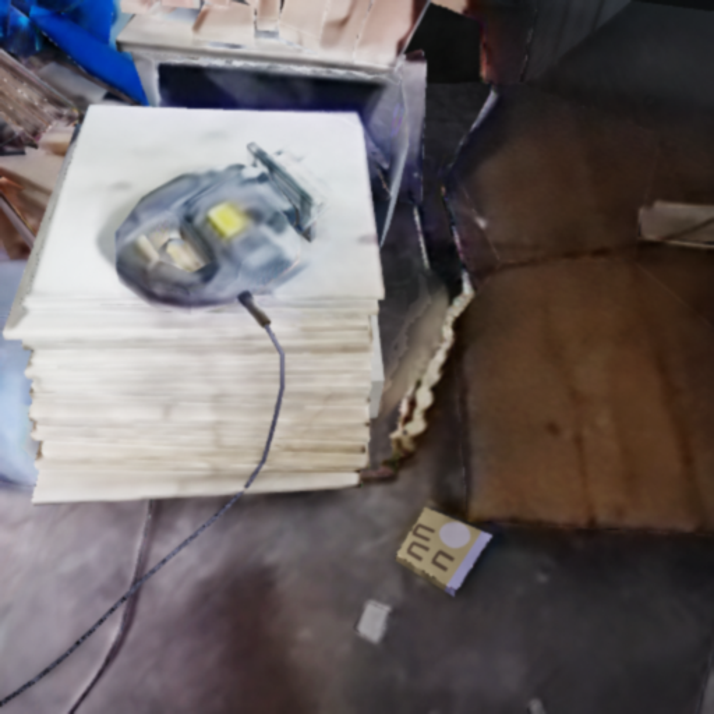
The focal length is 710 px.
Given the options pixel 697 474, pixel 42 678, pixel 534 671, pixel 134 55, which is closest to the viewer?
pixel 42 678

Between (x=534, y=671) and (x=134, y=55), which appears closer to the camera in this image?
(x=534, y=671)

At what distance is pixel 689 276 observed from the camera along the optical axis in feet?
4.74

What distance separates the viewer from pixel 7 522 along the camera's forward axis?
985 millimetres

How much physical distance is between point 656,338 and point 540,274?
245mm

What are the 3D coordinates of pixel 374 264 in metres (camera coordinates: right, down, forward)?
(0.023, -0.120, 0.924)

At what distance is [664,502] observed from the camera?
1.09 meters

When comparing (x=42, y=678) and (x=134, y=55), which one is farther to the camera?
(x=134, y=55)

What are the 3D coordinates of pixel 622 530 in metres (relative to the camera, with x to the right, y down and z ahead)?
(0.395, 0.258, 1.061)

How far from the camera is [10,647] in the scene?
882 mm

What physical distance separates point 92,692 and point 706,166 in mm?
1667

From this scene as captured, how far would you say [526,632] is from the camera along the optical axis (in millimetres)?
951

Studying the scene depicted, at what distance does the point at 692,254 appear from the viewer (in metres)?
1.49

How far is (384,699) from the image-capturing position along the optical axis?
0.88 meters

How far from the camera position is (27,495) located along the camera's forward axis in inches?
39.88

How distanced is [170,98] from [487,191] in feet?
2.26

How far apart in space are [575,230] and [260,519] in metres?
0.91
